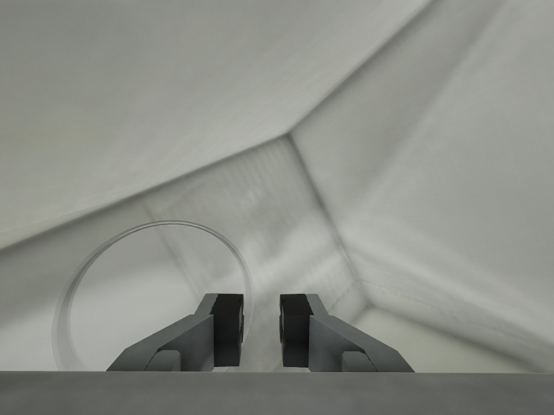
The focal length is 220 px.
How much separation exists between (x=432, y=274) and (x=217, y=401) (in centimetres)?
10.8

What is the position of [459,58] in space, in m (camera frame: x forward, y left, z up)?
(0.064, -0.051, 0.042)

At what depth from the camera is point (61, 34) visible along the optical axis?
22mm

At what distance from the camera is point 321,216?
141mm

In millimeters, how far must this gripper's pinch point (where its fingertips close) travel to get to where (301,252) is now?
50

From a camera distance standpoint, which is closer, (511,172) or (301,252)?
(511,172)

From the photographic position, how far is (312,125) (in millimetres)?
118

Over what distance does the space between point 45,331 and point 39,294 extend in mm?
14

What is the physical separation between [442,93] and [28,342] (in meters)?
0.167

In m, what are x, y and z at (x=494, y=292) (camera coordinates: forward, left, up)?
(0.087, -0.081, -0.032)

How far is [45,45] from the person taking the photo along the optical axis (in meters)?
0.022

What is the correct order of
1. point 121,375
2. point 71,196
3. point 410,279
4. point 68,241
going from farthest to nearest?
point 410,279
point 68,241
point 71,196
point 121,375

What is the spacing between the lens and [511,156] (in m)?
0.066

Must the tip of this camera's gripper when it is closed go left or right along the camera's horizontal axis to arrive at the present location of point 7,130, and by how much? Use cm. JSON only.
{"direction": "left", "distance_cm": 3.3}

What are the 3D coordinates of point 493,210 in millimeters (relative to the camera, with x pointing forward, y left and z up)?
(75, -70, -1)

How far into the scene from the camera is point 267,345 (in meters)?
0.116

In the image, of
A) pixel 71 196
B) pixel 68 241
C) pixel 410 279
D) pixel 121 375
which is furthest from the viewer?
pixel 410 279

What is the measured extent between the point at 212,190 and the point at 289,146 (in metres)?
0.056

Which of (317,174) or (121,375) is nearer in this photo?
(121,375)

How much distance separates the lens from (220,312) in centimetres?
6.8

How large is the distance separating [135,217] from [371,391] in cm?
10.2

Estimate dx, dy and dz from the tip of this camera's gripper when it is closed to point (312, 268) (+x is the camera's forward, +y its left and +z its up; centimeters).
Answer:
(4.6, -2.8, 0.4)

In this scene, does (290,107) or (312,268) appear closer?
(290,107)

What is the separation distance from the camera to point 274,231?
0.125 metres

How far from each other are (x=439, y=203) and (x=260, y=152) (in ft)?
0.288

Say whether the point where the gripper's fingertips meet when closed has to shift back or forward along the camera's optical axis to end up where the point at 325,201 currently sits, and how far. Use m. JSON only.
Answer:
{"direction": "forward", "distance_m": 0.051}

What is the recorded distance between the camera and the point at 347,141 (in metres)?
0.106
